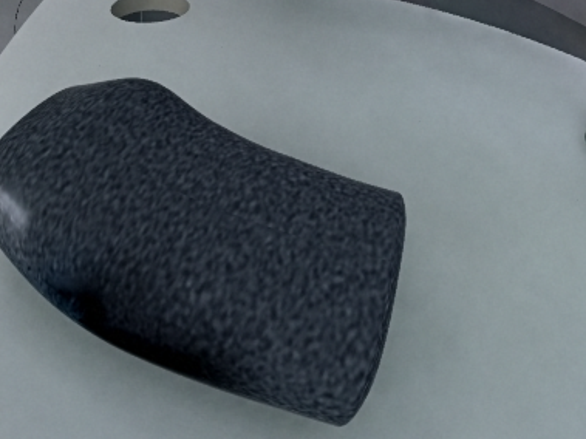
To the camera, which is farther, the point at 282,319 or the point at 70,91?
the point at 70,91

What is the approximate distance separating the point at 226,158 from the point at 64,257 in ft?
0.174

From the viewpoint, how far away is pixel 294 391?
72 mm

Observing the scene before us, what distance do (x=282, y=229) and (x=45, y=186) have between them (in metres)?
0.066

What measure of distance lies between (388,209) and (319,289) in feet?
0.106

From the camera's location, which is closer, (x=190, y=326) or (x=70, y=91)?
(x=190, y=326)

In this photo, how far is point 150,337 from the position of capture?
78mm

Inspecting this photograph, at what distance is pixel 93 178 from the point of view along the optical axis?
9.2 cm

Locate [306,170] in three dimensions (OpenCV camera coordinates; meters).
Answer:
(0.004, -0.014, 0.110)

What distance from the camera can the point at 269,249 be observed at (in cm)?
8.7

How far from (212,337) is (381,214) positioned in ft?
0.172

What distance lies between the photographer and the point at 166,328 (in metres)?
0.077

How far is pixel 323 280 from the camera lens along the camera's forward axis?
82 mm

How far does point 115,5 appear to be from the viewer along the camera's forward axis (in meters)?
0.230

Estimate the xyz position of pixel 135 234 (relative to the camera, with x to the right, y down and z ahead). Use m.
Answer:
(-0.039, 0.004, 0.088)

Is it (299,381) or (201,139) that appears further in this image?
(201,139)

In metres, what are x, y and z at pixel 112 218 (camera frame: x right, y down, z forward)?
(-0.046, 0.001, 0.089)

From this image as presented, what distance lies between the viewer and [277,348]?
74 mm

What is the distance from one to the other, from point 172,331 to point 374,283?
0.046m

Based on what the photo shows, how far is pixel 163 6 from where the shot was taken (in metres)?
0.259
